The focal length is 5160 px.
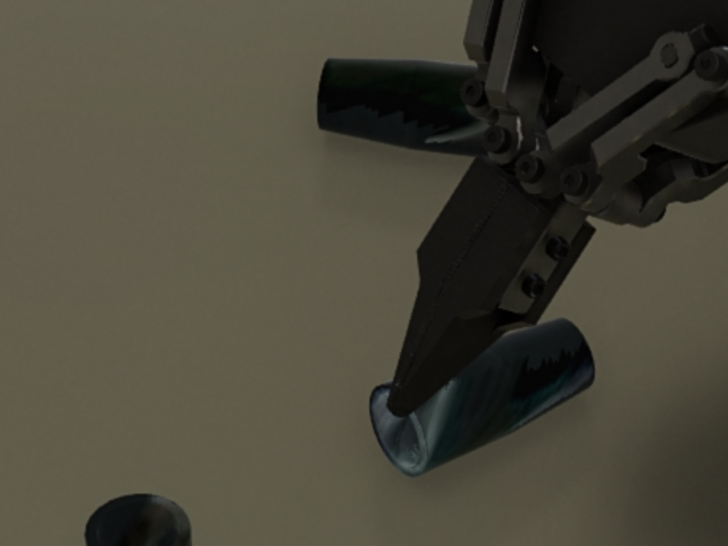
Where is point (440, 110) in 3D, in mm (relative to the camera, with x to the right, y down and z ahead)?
(19, -41, 1311)

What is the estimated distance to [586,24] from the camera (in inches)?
43.94

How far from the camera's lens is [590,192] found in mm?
1106

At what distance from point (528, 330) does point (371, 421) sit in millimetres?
44

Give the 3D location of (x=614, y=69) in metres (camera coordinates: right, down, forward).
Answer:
(0.054, -0.044, 1.108)

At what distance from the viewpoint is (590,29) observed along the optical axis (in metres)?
1.11

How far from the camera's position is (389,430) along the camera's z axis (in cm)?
124.1

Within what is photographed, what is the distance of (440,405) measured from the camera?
4.018 feet

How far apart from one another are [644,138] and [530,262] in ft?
0.15

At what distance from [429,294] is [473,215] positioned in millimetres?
21

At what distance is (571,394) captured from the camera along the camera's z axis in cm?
124.8

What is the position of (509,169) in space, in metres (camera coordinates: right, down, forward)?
(0.032, -0.023, 1.132)

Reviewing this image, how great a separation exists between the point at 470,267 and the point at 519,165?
1.04 inches

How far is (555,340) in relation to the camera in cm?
124.4

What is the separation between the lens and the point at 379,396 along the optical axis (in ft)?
4.05

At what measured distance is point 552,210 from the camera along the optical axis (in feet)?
3.68

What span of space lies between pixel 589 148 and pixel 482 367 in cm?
13.5

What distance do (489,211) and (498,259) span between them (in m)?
0.01
